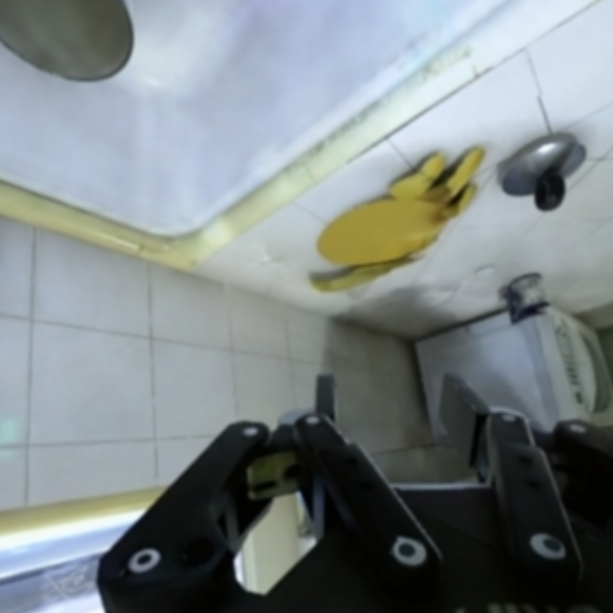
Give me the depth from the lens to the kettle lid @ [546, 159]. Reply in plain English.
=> It's about 367 millimetres away.
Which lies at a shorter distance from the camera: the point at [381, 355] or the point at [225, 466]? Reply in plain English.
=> The closer one is the point at [225, 466].
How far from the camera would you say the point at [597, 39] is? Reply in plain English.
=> Around 290 millimetres.
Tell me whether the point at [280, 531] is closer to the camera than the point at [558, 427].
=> No.
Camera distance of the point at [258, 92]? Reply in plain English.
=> Estimated at 423 millimetres.
